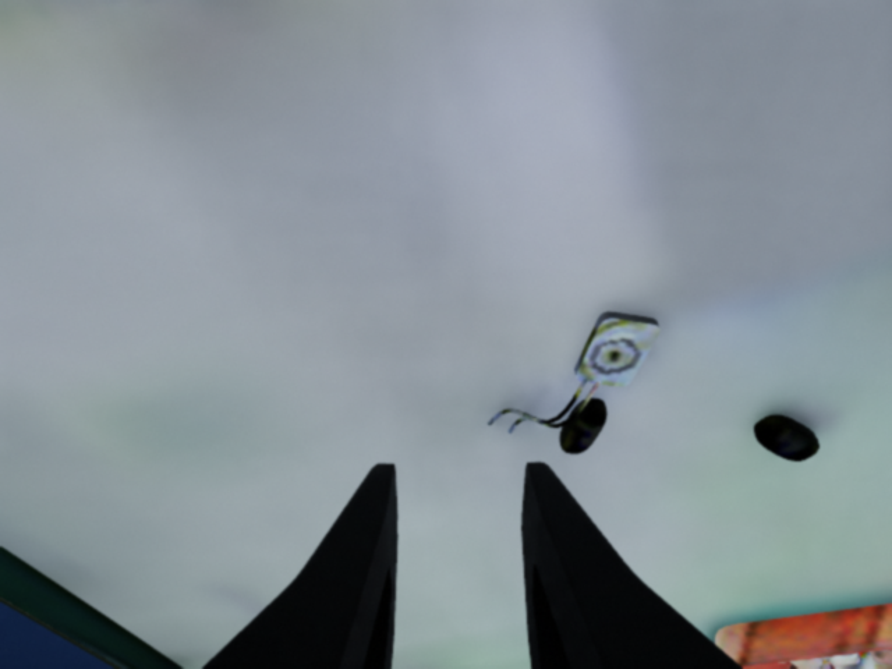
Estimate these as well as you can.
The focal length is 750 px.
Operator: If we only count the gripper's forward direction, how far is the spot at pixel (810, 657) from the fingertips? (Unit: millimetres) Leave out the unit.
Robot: 84
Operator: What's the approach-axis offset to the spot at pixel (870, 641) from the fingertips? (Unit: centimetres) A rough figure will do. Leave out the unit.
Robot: 9
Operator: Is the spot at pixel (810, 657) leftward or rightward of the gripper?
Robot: right
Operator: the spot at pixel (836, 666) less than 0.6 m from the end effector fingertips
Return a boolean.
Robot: True
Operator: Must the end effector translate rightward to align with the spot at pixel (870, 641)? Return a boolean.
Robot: True
